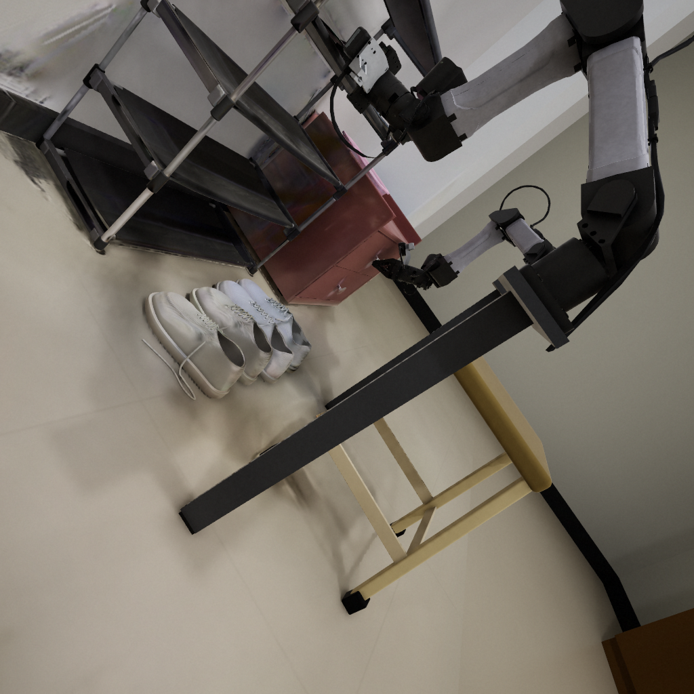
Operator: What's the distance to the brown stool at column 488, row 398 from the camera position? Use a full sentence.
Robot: The distance from the camera to the brown stool at column 488, row 398 comes out to 729 millimetres.
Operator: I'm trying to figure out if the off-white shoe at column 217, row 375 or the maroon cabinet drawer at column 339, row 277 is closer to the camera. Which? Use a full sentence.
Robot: For the off-white shoe at column 217, row 375 versus the maroon cabinet drawer at column 339, row 277, closer to the camera is the off-white shoe.
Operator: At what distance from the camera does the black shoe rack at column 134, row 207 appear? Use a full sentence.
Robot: In this image, the depth of the black shoe rack at column 134, row 207 is roughly 782 millimetres.
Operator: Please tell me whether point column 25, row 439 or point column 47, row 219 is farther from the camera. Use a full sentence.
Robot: From the camera's viewpoint, the farther of point column 25, row 439 and point column 47, row 219 is point column 47, row 219.
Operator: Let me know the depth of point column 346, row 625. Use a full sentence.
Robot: The distance from the camera to point column 346, row 625 is 787 millimetres.
